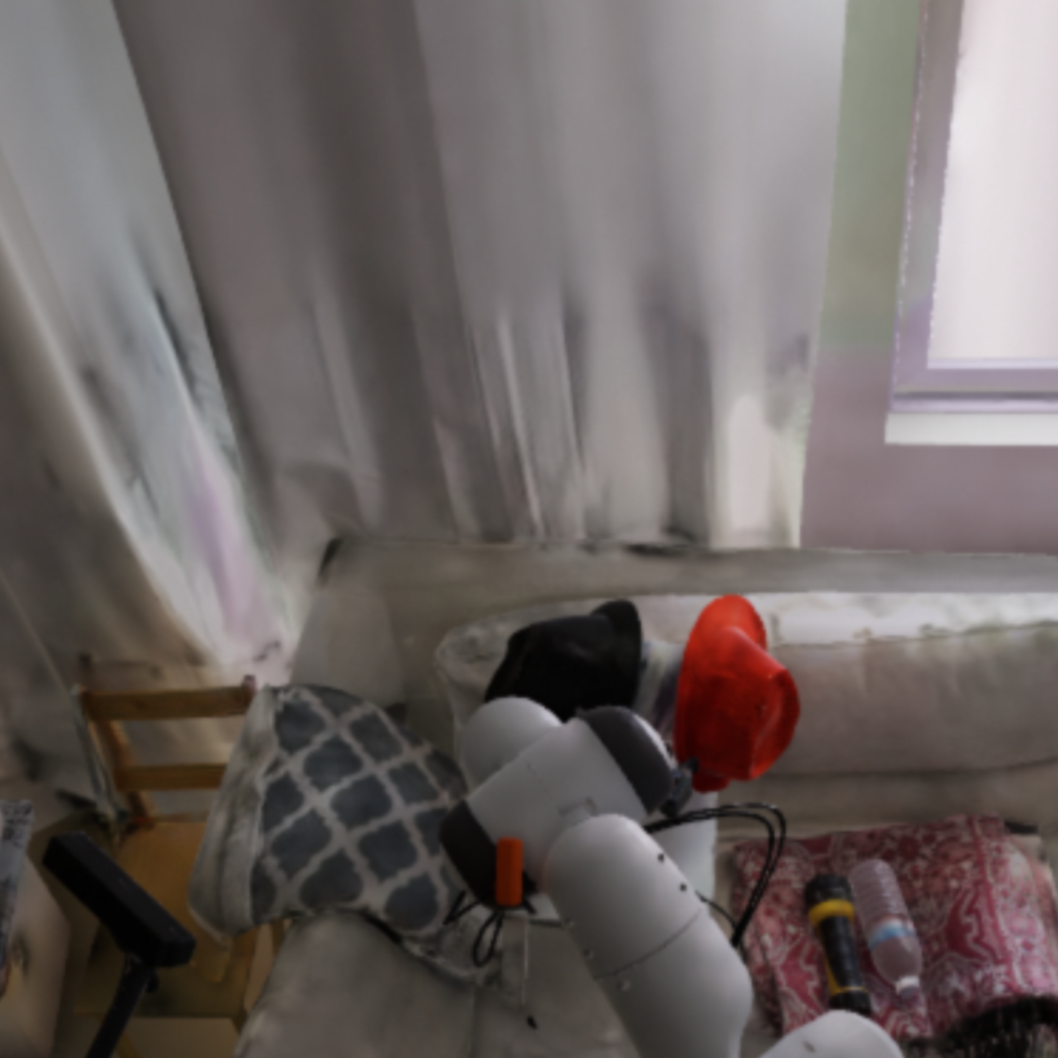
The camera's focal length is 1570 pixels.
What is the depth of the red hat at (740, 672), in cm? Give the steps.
Real size ≈ 23.0 cm
Edges: (729, 779), (749, 601)
Size in pixels = √((749 − 729)² + (779 − 601)²) = 179 px
Distance from the camera = focal length × real size / size in pixels = 1570 × 23.0 / 179 = 201.7 cm
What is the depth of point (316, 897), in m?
2.083
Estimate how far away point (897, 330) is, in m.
2.171
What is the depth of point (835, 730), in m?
2.169
